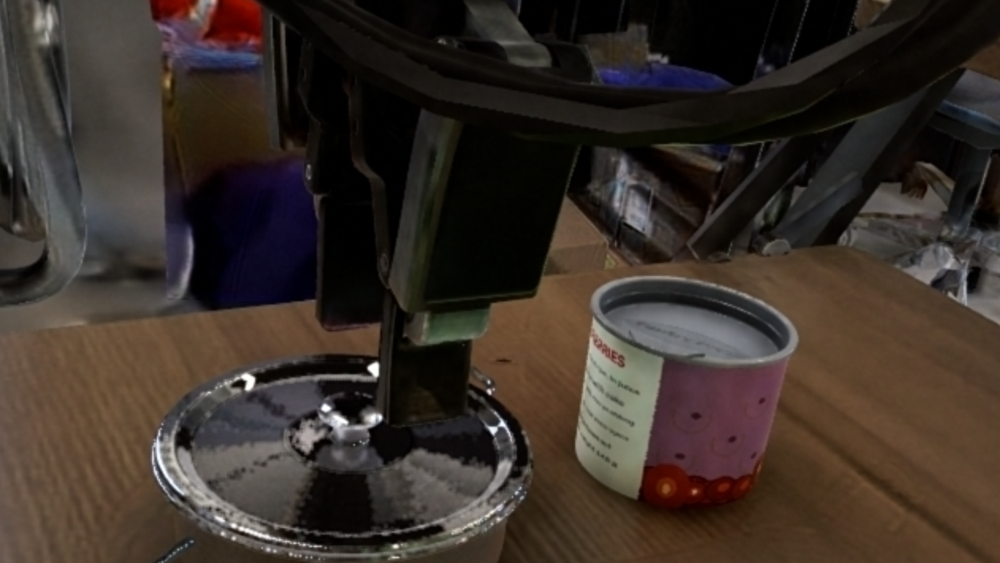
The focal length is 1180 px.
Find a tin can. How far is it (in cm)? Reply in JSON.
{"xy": [655, 390], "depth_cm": 35.1}
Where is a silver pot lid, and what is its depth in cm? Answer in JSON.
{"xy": [263, 481], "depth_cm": 29.6}
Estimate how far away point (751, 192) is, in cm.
56.6
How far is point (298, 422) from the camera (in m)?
0.320
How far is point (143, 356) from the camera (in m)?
0.407
